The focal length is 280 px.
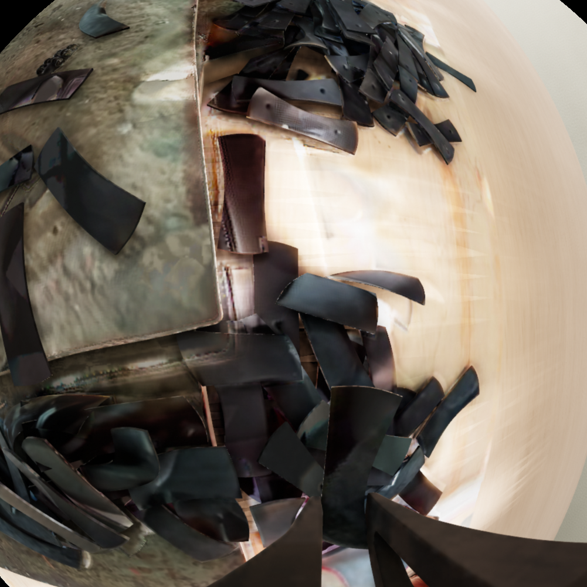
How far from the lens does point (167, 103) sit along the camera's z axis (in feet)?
0.254

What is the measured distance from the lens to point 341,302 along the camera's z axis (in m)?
0.110

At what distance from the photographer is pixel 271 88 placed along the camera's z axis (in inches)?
4.54

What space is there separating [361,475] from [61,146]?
0.147 metres

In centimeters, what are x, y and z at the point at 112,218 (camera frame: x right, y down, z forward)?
(-5.5, -2.4, 7.0)

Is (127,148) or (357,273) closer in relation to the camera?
(127,148)

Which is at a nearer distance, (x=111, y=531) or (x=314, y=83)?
(x=111, y=531)

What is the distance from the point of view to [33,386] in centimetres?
7.2

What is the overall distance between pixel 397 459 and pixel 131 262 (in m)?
0.136

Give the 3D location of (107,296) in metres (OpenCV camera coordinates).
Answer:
(-0.055, 0.000, 0.070)

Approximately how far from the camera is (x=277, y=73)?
11.7cm

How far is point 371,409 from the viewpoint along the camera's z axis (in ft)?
0.230

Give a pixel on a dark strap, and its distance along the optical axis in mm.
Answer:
[2, 249], 57 mm

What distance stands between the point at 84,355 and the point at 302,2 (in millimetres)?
228

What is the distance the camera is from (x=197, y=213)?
0.257ft

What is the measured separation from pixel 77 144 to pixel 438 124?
20.5 cm

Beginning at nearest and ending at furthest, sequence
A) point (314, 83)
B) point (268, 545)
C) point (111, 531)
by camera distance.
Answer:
point (111, 531), point (268, 545), point (314, 83)

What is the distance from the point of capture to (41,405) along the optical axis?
0.063 m
